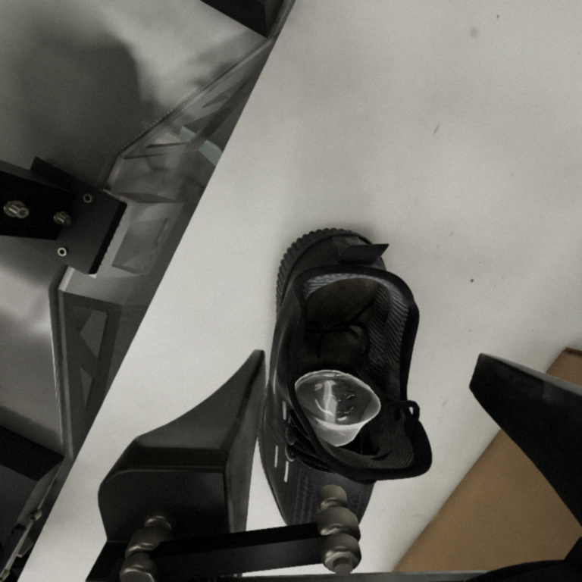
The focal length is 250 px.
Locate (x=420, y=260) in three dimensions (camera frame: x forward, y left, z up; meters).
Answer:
(0.214, -0.112, 0.027)

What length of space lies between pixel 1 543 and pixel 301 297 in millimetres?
352

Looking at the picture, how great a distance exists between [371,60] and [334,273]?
0.20 m

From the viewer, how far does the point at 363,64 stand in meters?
0.19

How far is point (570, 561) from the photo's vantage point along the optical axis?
0.03 metres

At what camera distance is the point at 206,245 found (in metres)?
0.21

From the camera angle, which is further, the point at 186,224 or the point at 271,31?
the point at 186,224

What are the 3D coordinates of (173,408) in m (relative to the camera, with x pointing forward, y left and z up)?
(0.227, 0.108, -0.108)

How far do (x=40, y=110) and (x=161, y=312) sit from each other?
193 mm

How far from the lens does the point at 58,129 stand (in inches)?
8.11

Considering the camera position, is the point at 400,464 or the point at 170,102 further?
the point at 170,102

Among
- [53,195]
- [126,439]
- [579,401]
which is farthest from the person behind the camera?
[126,439]

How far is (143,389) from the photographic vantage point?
22.4 centimetres

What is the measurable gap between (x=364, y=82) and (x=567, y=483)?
0.843 ft

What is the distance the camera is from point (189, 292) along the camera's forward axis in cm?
21.3

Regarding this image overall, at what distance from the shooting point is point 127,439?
0.753 feet

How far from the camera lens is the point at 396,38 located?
0.628 ft
